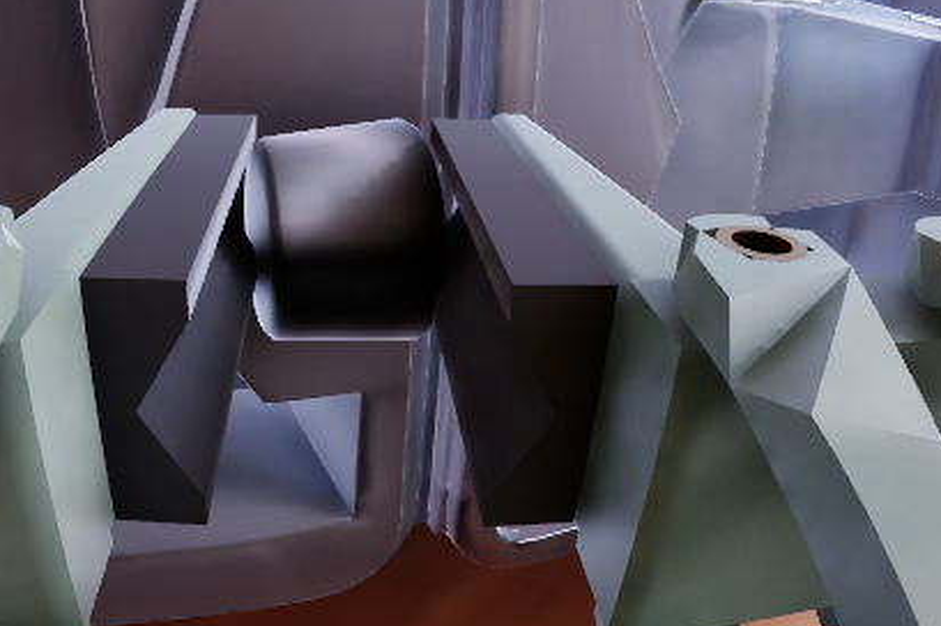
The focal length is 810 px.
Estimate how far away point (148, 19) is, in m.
0.11
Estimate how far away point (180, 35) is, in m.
0.11
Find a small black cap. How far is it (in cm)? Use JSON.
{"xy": [348, 215], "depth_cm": 9.0}
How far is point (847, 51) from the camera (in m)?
0.20
